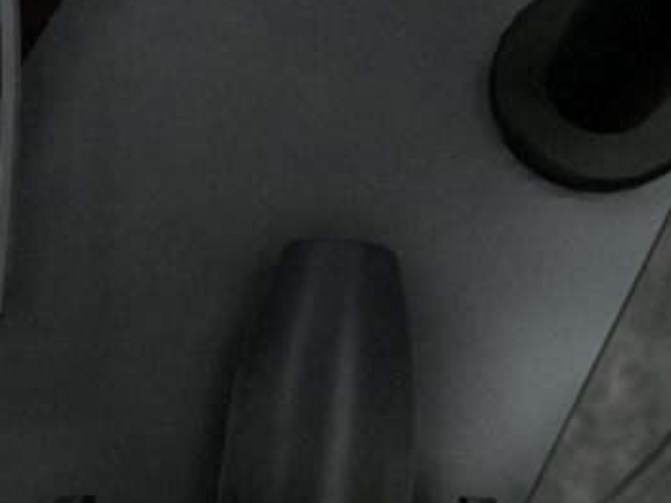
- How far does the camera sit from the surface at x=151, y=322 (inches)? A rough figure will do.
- 7 in
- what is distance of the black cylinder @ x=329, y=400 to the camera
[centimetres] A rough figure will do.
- 15 cm
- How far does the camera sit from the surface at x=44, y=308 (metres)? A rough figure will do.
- 0.19 m
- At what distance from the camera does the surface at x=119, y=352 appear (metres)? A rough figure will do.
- 0.19 m
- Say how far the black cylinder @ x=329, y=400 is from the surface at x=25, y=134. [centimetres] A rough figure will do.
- 11 cm
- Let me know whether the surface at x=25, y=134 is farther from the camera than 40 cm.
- no
